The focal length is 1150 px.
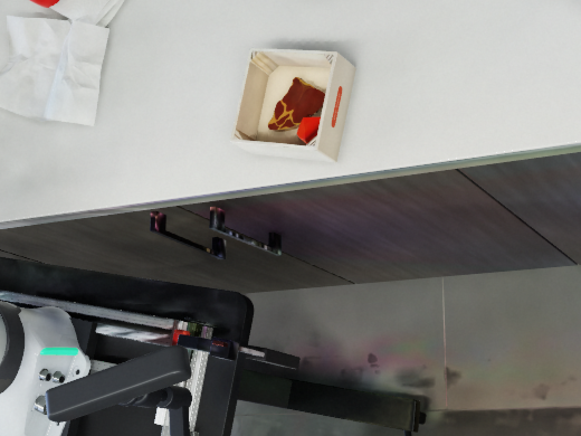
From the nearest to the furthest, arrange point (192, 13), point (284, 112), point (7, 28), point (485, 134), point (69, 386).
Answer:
point (69, 386) < point (485, 134) < point (284, 112) < point (192, 13) < point (7, 28)

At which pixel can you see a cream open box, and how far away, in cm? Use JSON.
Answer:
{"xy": [273, 77], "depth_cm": 160.0}

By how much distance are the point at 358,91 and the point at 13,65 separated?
1.979 feet

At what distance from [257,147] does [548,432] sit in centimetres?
97.1

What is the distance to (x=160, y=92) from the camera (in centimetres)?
168.9

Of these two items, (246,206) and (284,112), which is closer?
(284,112)

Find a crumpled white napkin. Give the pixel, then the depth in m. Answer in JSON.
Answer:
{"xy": [68, 62], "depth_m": 1.740}

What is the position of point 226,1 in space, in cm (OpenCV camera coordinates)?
(-9.3, -31.3, 167.1)

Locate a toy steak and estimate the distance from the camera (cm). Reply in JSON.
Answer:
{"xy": [302, 102], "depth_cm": 155.8}

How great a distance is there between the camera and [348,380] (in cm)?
238.8

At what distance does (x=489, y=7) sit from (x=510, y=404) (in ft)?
3.232

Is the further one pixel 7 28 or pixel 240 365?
pixel 7 28

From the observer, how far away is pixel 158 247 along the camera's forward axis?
2004mm

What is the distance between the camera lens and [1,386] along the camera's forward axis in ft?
5.039

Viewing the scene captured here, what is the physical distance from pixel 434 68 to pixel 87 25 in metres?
0.555

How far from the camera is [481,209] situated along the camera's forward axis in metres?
1.747

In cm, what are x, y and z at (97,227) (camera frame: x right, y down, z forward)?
(-31.4, 1.5, 186.2)

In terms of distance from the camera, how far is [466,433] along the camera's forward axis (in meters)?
2.254

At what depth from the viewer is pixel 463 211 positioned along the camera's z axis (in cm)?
176.0

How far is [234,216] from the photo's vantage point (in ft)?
5.869
